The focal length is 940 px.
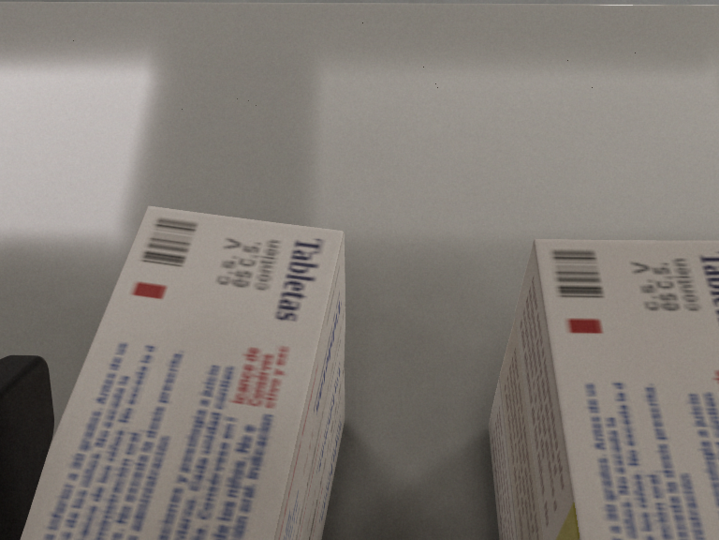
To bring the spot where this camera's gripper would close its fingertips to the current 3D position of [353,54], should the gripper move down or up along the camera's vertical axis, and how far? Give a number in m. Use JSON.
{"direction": "up", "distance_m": 0.097}

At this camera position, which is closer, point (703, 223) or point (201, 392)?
point (201, 392)

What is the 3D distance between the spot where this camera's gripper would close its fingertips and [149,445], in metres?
0.070

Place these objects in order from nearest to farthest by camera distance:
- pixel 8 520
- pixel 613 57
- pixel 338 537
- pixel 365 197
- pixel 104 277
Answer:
1. pixel 8 520
2. pixel 338 537
3. pixel 104 277
4. pixel 365 197
5. pixel 613 57

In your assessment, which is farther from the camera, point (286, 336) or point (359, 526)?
point (359, 526)

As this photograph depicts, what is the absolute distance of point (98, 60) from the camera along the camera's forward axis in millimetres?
349

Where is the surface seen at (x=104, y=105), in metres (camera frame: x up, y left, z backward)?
(0.059, 0.091, -0.334)

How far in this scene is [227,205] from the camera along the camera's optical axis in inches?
11.98

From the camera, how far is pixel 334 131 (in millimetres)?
327

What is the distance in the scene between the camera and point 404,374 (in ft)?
0.870

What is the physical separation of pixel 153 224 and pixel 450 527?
0.354 ft

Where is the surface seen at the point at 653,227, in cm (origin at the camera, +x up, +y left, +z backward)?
(1.4, -9.4, -30.1)

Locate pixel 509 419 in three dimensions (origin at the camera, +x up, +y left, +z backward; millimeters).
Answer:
(-35, -35, -220)

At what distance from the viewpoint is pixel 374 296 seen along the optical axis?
0.925 ft

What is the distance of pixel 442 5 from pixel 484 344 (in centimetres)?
16.2

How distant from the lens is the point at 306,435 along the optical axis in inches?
6.94

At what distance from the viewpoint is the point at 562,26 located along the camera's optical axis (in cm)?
36.5

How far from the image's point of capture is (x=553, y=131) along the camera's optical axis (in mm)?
328

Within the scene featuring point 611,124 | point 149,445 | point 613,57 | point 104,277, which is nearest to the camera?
point 149,445

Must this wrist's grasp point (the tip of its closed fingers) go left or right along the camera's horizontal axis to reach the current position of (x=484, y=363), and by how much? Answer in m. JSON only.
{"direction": "right", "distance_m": 0.028}

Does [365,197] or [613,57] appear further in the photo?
[613,57]

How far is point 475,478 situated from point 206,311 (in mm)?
99

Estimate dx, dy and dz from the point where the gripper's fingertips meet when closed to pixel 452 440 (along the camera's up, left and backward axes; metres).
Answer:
(-0.029, -0.018, -0.142)

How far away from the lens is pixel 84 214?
301mm

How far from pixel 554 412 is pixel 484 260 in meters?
0.122

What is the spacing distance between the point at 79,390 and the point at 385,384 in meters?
0.110

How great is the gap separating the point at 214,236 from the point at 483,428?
10.1 cm
